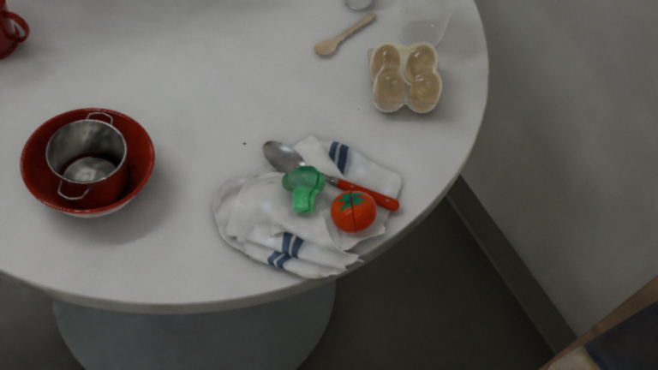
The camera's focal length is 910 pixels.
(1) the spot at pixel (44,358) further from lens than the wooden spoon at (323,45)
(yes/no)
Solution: Yes.
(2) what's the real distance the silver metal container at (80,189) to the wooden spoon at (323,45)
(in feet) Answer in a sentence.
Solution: The vector from the silver metal container at (80,189) to the wooden spoon at (323,45) has a length of 1.4 feet.
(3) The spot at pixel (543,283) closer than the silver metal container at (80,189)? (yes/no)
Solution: No.
